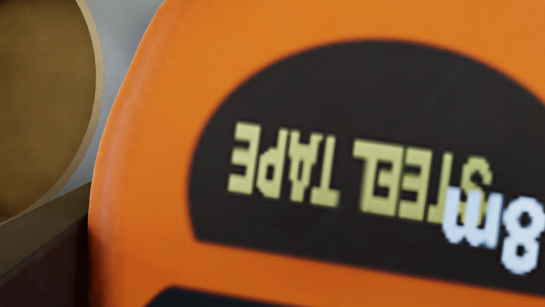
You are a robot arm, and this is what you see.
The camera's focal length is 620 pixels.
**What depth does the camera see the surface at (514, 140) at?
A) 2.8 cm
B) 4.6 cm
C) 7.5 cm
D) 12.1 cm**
C

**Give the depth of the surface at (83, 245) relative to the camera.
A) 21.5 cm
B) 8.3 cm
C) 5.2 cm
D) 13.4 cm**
B

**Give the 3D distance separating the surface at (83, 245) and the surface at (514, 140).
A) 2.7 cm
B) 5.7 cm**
B

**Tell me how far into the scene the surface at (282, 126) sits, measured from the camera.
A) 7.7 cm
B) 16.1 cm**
A

